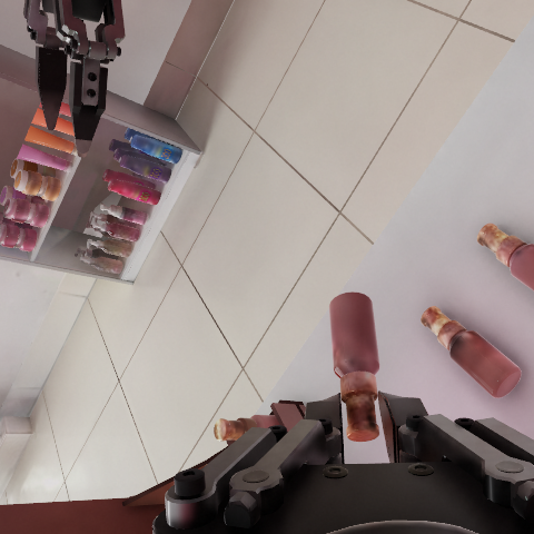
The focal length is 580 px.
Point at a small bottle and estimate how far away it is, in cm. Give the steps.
Location: (347, 326)
Endpoints: (347, 292), (365, 441)
Size in pixels = sqrt((365 - 347)^2 + (441 - 292)^2) = 150 px
Real size ≈ 6.0 cm
Depth = focal length * real size / size in pixels = 580 * 6.0 / 150 = 23.2 cm
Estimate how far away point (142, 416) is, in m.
2.020
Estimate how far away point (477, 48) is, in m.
1.304
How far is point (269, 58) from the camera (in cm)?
190.1
